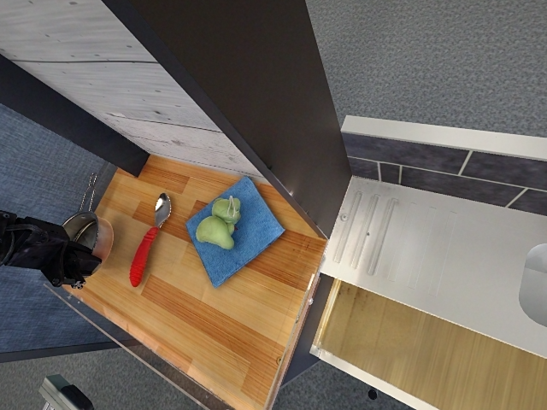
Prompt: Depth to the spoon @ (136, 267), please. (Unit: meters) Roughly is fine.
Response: 0.39 meters.

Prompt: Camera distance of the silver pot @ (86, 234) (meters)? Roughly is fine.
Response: 0.43 meters.

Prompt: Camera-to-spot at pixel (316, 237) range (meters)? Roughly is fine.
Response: 0.33 meters.

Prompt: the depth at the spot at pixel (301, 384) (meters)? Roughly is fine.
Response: 0.82 meters.

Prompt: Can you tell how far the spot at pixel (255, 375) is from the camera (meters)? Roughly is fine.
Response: 0.31 meters.

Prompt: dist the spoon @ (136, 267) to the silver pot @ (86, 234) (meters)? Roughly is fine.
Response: 0.11 meters.

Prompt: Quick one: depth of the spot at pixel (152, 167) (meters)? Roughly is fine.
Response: 0.47 meters.

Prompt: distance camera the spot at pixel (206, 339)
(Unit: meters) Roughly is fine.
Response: 0.34 meters.

